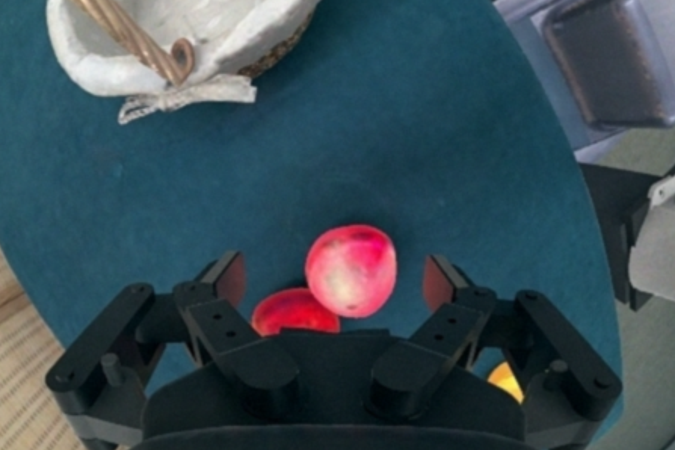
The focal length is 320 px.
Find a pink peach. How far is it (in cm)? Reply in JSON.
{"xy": [355, 274], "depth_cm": 21.9}
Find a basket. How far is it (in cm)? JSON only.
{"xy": [189, 17], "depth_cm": 24.2}
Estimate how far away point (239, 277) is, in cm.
13.4
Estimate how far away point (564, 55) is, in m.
0.397
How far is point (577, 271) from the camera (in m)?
0.305
